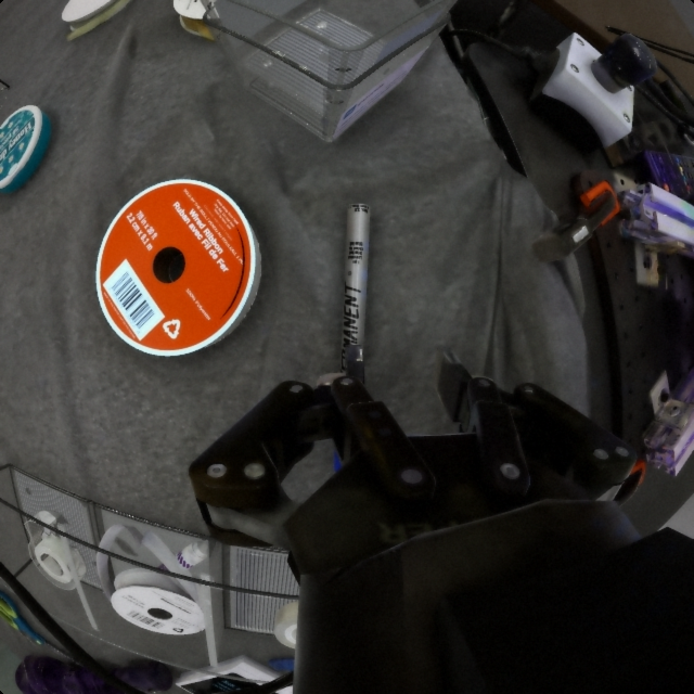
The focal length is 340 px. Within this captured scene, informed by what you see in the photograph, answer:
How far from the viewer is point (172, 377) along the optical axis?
194mm

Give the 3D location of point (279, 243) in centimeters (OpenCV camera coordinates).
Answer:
(-4.0, -6.2, 19.2)

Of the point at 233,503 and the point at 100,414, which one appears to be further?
the point at 100,414

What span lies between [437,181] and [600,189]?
0.139 m

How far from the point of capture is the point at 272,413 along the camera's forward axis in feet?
0.337

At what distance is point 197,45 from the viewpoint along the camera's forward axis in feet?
0.551

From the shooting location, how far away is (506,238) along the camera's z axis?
0.203 meters

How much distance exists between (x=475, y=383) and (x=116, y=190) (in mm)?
244

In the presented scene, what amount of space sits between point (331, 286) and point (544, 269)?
5.79 inches

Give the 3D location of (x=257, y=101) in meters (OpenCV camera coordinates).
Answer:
(-0.061, -0.167, 0.181)

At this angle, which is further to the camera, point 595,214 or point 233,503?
point 595,214

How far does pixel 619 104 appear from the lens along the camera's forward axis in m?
0.150

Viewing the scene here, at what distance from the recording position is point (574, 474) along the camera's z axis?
8.6cm

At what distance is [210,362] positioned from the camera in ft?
0.643

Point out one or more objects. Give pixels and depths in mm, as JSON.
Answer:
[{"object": "emergency stop box", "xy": [596, 112], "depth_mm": 159}, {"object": "clear box", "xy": [290, 90], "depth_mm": 140}, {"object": "orange ribbon spool", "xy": [132, 258], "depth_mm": 159}]

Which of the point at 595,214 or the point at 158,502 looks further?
the point at 158,502

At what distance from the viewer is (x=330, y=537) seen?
63mm

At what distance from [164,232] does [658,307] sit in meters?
0.397
